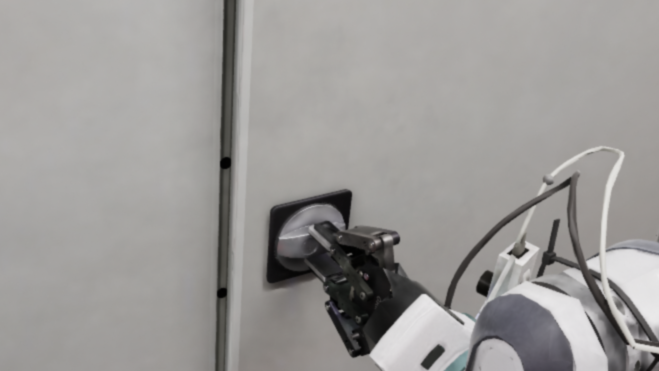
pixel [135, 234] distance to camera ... 30.4 inches
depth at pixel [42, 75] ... 26.0 inches
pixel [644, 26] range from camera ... 37.3 inches
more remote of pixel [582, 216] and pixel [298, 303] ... pixel [582, 216]
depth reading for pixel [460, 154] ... 35.3 inches
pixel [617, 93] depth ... 38.6 inches
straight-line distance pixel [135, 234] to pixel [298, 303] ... 7.6 inches
